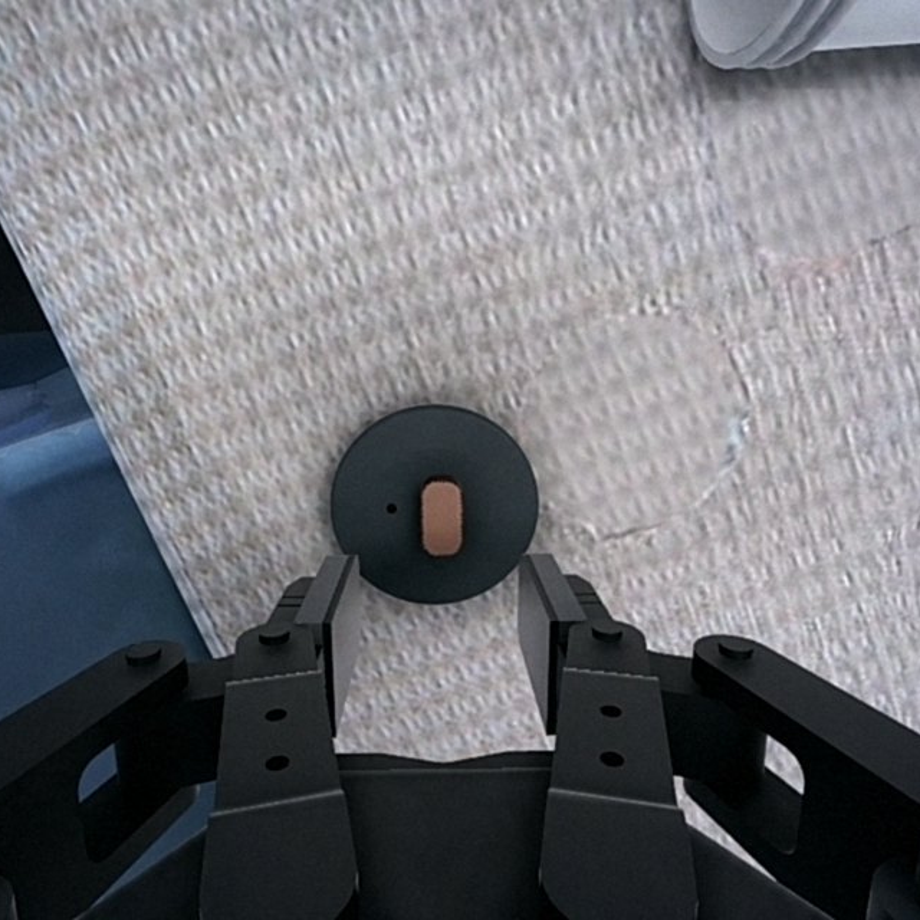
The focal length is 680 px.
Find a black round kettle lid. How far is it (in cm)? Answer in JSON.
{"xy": [401, 499], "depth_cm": 19.6}
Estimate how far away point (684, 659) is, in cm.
11.2
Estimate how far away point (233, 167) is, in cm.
18.6
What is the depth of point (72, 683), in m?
0.096
